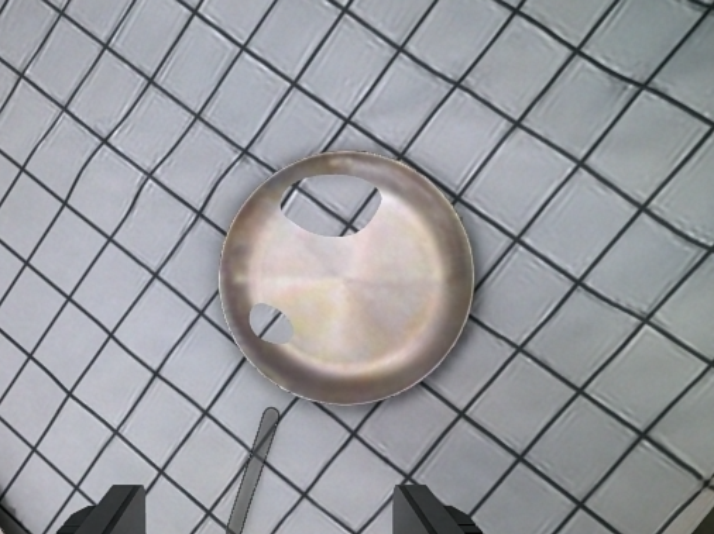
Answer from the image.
(1) Does a 0.2 m opening suffice to grasp the silver plate at (371, 295) across its width?
A: Yes B: No
Solution: A
